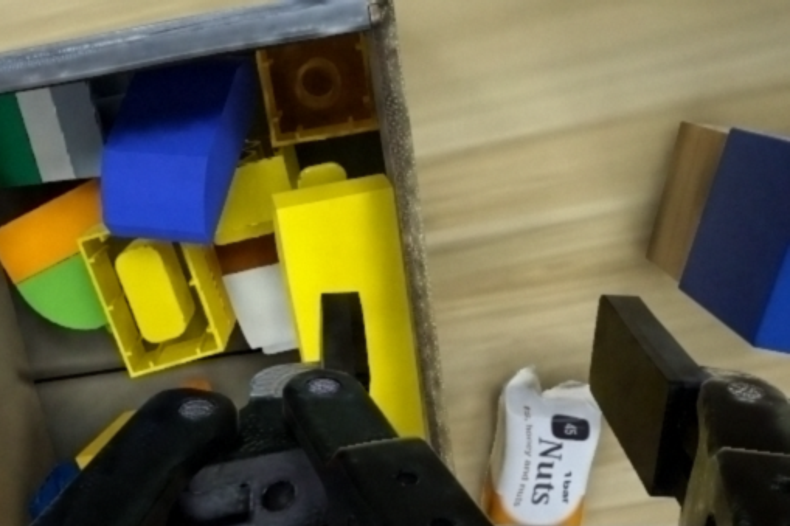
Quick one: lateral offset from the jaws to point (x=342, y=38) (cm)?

Left by 2.4 centimetres

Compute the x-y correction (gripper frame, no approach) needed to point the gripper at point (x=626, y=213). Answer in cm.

Right by 8.2 centimetres / down by 1.9 centimetres

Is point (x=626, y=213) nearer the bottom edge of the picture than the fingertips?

No

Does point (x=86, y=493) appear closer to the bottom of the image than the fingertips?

Yes

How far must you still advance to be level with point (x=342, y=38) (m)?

0.110 metres

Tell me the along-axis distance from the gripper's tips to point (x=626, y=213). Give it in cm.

14.1 centimetres

